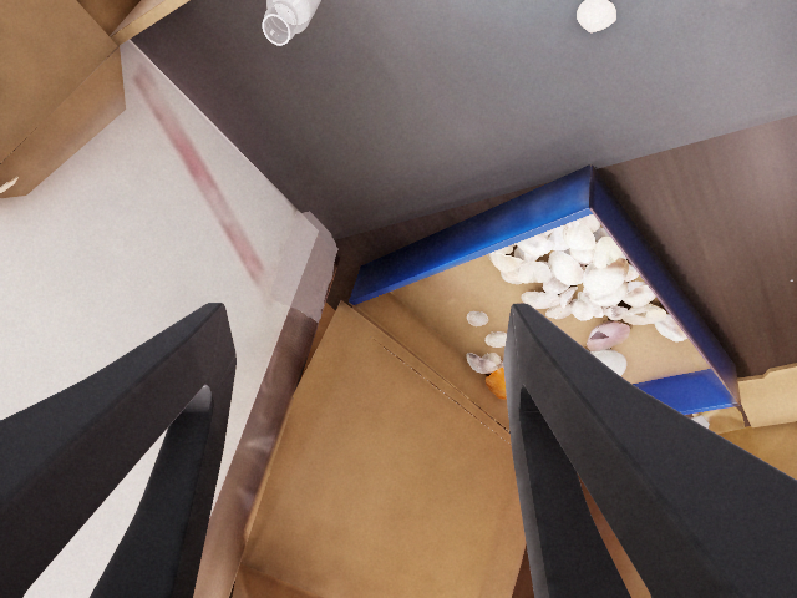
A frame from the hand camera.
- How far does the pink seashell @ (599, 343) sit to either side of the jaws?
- Right: 178 millimeters.
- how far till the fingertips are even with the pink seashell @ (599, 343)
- 299 millimeters.
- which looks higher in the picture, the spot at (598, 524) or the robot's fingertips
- The robot's fingertips.
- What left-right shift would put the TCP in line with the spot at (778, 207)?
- Right: 250 millimeters.
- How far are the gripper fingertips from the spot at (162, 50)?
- 345 millimeters.
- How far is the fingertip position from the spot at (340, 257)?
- 404 millimeters.
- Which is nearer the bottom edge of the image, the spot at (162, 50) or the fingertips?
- The fingertips.
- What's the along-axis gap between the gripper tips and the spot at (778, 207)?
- 258 millimeters.
